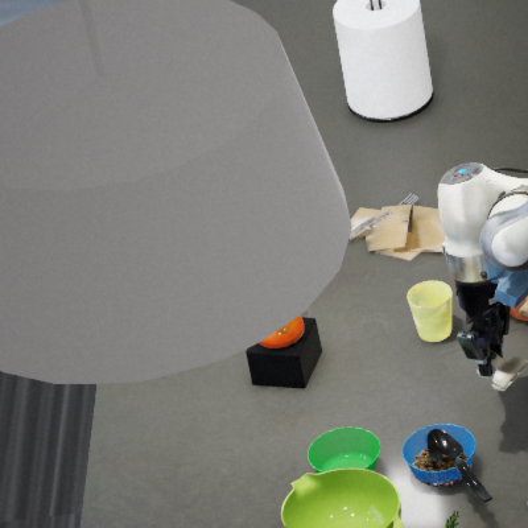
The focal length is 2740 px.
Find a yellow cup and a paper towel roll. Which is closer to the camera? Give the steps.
Yellow cup: at (437, 312), depth ≈ 465.8 cm
Paper towel roll: at (391, 34), depth ≈ 517.5 cm
Depths: 465.8 < 517.5
Closer to the camera: yellow cup
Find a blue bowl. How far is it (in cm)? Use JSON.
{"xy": [463, 437], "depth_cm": 444.1}
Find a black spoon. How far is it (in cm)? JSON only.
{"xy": [446, 445], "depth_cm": 443.5}
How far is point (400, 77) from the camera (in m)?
5.232
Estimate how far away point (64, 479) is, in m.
5.978
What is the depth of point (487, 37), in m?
5.494
